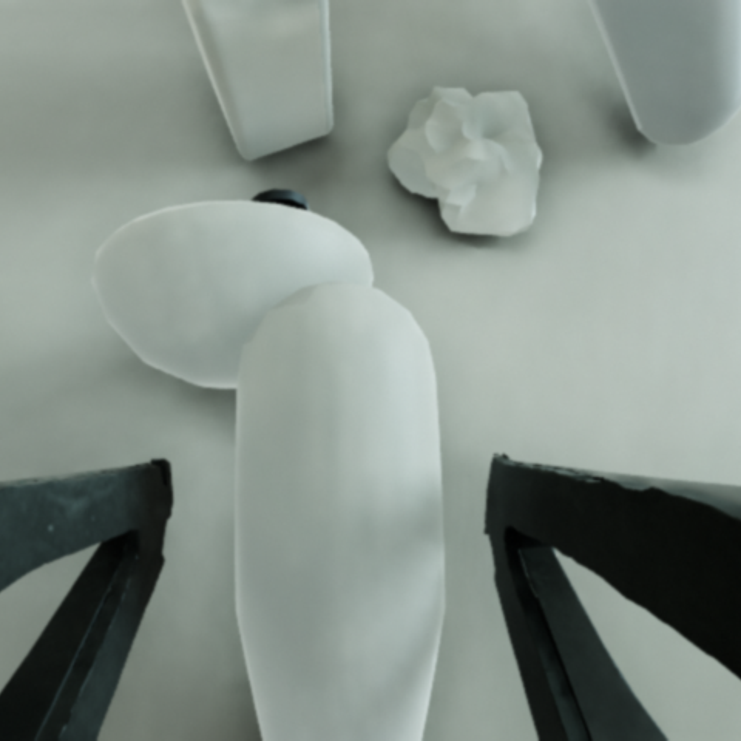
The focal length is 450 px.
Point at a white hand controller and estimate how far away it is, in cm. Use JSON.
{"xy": [249, 263], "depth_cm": 7.0}
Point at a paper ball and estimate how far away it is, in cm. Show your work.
Location: (463, 153)
Endpoints: (387, 156), (540, 165)
Size in the image = sqrt((540 - 387)**2 + (165 - 156)**2) = 153 px
Real size ~ 4.1 cm
Distance from the camera = focal length * real size / size in the image = 450 * 4.1 / 153 = 12.1 cm
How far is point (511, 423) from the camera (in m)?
0.119
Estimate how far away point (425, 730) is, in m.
0.105
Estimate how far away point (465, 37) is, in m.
0.143
